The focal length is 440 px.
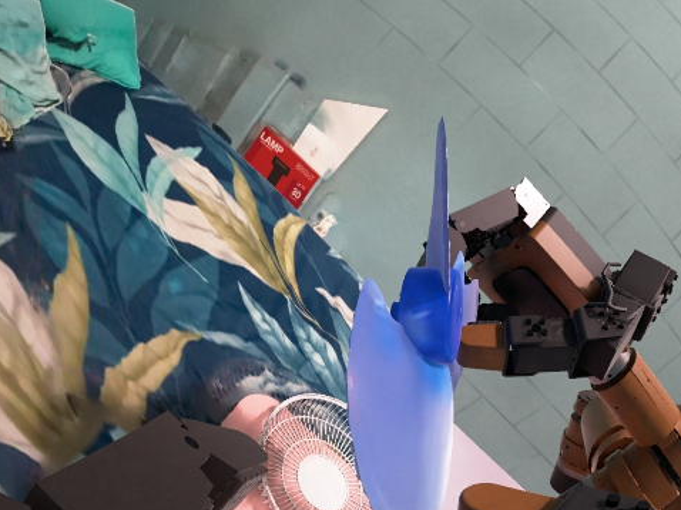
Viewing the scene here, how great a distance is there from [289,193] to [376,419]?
131.1 centimetres

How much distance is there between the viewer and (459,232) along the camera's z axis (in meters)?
0.275

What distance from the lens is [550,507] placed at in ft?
0.305

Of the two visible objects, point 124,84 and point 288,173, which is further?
point 288,173

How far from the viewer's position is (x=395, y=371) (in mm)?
171

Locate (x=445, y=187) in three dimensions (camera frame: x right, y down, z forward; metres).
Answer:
(0.043, -0.028, 0.176)

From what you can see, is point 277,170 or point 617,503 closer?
point 617,503

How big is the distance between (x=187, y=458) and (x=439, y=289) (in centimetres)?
14.1

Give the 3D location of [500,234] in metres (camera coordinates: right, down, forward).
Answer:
(0.127, -0.016, 0.332)

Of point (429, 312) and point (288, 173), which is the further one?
point (288, 173)

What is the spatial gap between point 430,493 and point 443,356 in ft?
0.217

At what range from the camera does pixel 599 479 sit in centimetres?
33.4

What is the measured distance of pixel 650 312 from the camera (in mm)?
220

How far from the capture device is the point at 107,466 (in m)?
0.054

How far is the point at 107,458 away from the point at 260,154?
4.679 feet

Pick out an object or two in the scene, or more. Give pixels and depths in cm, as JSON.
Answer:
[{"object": "blue fan blade", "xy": [408, 482], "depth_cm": 15.8}, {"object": "white flat panel", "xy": [314, 144], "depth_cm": 136.5}]

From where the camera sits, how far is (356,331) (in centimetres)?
15.0

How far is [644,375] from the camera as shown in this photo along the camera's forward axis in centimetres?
29.7
